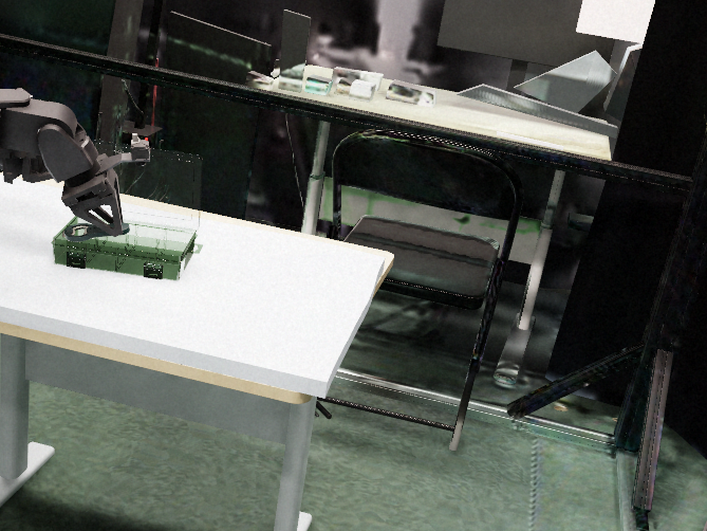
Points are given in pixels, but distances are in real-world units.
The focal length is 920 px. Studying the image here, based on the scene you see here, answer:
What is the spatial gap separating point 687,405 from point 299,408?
120.9 cm

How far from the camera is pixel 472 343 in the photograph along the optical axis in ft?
9.39

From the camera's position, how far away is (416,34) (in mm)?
3140

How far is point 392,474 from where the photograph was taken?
2.12 metres

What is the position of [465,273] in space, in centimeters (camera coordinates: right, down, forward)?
(27.7, 2.0, 225.5)

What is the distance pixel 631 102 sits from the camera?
2274mm

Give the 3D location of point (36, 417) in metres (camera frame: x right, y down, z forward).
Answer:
(-0.734, 0.351, 2.133)

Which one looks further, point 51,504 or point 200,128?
point 200,128

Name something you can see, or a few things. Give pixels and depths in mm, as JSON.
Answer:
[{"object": "folding chair", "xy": [390, 156], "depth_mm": 2050}]

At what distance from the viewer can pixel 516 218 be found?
2109 mm

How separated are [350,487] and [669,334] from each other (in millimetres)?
855

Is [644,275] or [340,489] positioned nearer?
[340,489]

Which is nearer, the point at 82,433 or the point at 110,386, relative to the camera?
the point at 110,386

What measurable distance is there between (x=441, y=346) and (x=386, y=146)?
3.123 feet

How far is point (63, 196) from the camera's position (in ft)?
4.28

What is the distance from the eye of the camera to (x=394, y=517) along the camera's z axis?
1.97 m

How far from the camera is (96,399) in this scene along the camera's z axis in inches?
88.29

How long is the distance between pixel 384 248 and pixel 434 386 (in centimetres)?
46.9
